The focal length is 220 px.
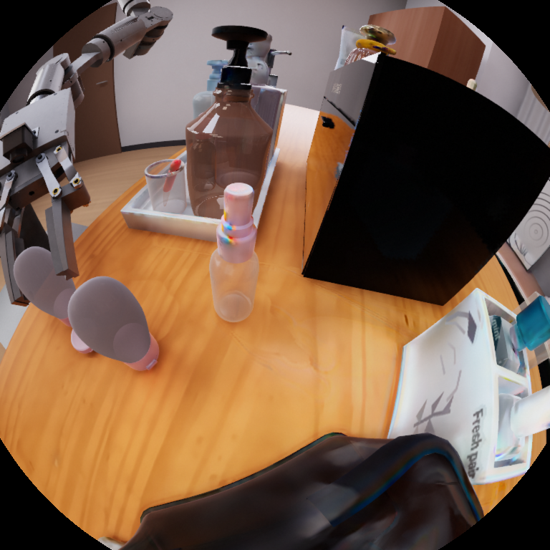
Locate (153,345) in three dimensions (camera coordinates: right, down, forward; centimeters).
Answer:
(-8.5, 5.0, 13.3)

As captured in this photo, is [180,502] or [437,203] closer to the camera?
[180,502]

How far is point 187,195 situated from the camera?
0.825ft

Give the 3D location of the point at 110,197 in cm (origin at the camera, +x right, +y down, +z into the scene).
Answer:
(-140.2, -66.3, 143.2)

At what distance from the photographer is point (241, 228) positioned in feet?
0.348

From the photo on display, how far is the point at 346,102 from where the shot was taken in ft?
0.436

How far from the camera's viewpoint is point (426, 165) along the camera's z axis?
110mm

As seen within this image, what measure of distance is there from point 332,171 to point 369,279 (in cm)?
11.0

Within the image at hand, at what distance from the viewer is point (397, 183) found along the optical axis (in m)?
0.126

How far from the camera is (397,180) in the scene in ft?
0.407

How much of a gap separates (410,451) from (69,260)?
0.706 feet

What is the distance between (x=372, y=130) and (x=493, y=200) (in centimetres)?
12.2

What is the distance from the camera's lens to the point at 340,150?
13.8 centimetres

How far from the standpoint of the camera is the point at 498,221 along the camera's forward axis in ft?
0.394

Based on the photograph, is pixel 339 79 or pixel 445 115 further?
pixel 339 79

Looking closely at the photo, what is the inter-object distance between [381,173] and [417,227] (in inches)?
2.31

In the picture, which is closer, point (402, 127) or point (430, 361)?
point (402, 127)
